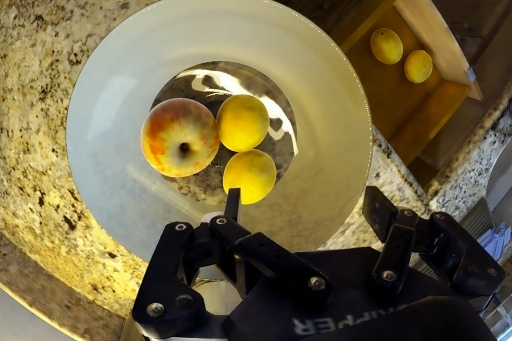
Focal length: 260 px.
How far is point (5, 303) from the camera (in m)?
0.274
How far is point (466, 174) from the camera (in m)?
0.377
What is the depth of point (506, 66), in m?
0.374
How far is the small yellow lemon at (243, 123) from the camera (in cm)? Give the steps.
Physical size ≈ 5.9 cm
Endpoints: (237, 94), (249, 150)
Size in the image = √((249 − 237)² + (150 − 94)²) = 57 px
Distance from the camera = focal length × physical size ÷ size in the image = 260 × 5.9 ÷ 57 = 26.9 cm
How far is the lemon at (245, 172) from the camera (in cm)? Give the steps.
Physical size ≈ 5.5 cm
Endpoints: (228, 161), (270, 189)
Size in the image = √((270 − 228)² + (189 − 161)²) = 50 px
Distance from the camera = focal length × physical size ÷ size in the image = 260 × 5.5 ÷ 50 = 28.6 cm
